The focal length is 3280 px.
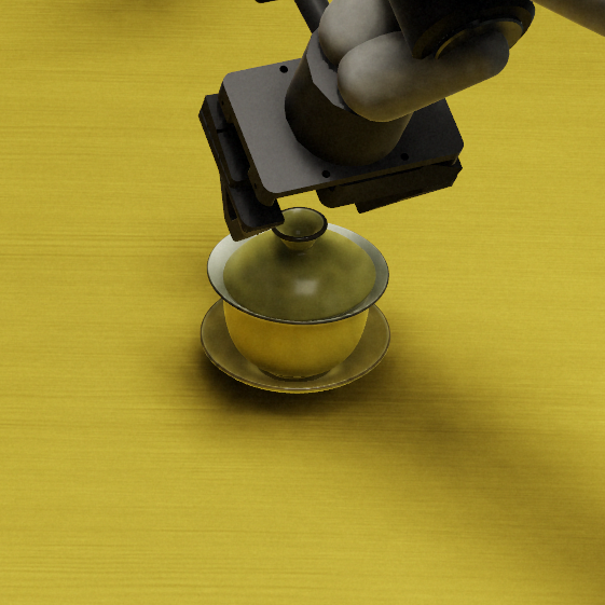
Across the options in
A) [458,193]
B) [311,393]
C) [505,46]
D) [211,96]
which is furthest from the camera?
[458,193]

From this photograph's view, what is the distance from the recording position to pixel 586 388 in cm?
164.9

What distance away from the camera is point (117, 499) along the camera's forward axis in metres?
1.57

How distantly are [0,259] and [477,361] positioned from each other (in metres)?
0.26

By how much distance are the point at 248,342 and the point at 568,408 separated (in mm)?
164

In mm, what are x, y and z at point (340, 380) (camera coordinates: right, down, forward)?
(19, 38, 1623)

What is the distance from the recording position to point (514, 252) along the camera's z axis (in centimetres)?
174.6

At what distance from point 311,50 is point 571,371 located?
272mm

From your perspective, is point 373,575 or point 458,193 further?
point 458,193

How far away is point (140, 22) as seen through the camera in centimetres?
193.5

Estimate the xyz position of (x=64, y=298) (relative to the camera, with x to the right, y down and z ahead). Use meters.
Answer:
(-0.124, -0.002, 1.706)

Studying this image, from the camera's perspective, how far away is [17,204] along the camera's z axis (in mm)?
1777

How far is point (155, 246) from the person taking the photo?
1.75 metres

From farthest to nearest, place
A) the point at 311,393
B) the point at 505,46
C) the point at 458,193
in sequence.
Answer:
the point at 458,193 → the point at 311,393 → the point at 505,46

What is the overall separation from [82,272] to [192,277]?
0.06m

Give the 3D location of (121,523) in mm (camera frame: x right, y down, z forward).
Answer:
(-86, 105, 1558)

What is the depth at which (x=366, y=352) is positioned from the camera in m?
1.65

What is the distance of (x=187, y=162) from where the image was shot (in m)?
1.81

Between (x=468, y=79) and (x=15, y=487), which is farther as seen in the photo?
(x=15, y=487)

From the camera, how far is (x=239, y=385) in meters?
1.65

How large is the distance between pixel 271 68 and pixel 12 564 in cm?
26.1

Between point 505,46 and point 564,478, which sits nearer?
point 505,46

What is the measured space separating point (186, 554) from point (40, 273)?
24.3 cm
